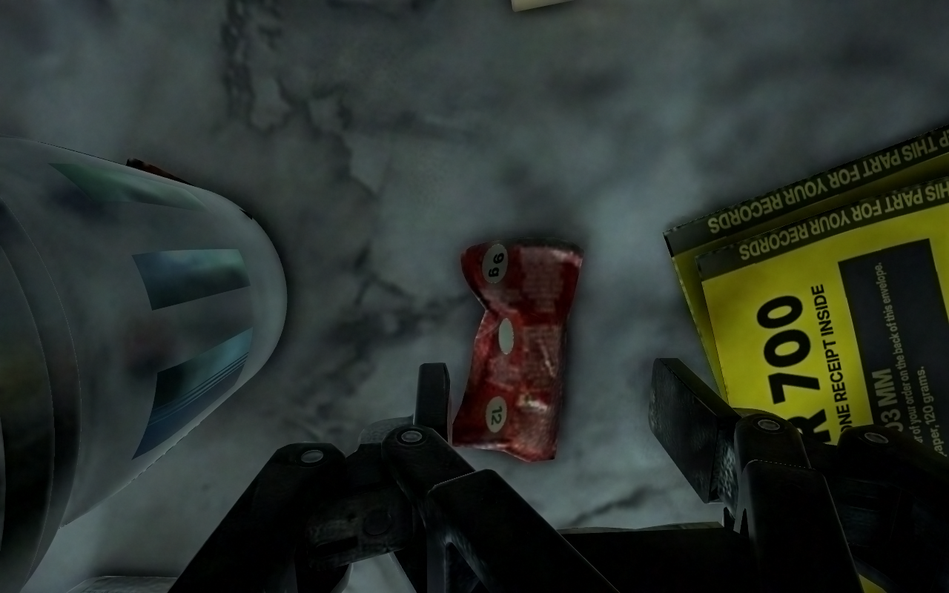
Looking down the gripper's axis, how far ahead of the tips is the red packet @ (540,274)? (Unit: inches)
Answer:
0.4 in
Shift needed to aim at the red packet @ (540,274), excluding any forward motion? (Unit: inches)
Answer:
left: 0.0 in, up: 1.2 in
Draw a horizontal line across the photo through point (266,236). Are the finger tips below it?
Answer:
yes
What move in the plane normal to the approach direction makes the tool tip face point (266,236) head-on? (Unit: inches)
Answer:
left: 3.2 in, up: 1.6 in
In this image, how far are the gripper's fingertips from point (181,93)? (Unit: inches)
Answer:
5.4 in
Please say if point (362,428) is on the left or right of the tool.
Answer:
left
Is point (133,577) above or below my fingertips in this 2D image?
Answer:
below
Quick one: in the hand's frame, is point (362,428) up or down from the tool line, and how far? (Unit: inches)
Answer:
down: 0.8 in
